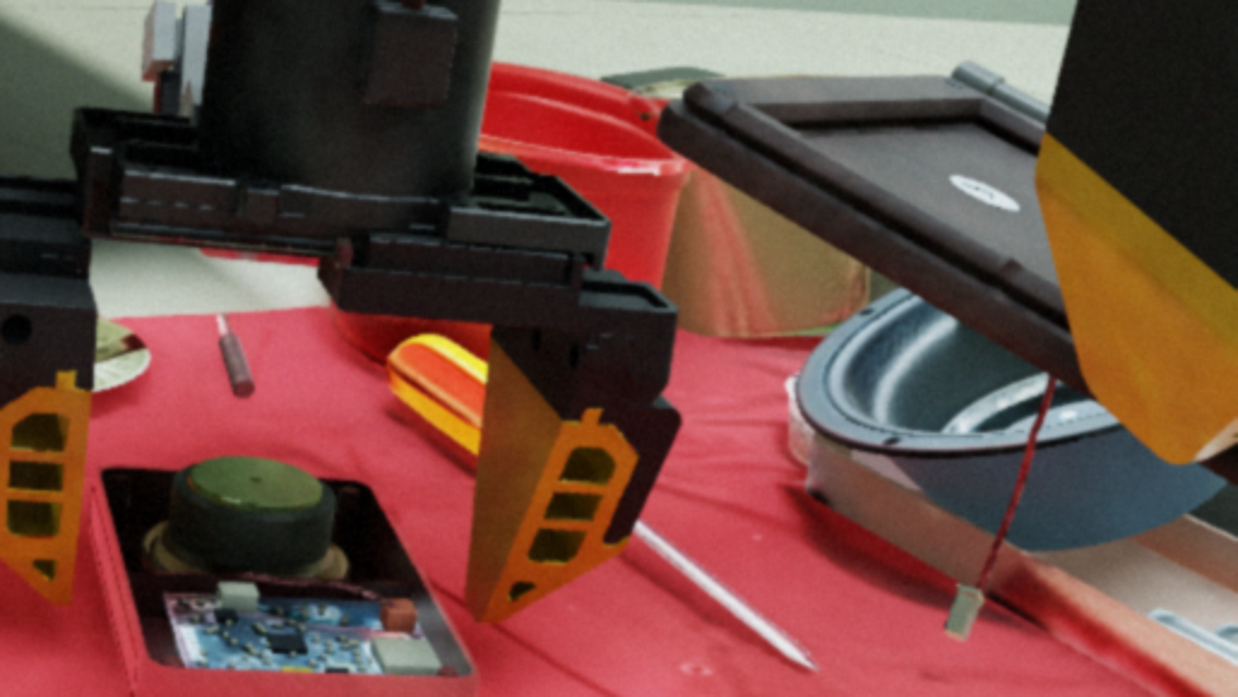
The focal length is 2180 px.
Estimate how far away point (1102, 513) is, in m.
0.56
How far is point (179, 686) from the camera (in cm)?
42.0
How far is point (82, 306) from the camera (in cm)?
41.8
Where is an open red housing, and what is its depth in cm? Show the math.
Location: (340, 678)
Opposite edges: (106, 605), (446, 614)
Size in pixels = √((446 - 106)² + (614 - 605)²) = 340 px
Real size ≈ 7.2 cm
Distance = focal length · real size / size in pixels = 2180 · 7.2 / 340 = 46.2 cm
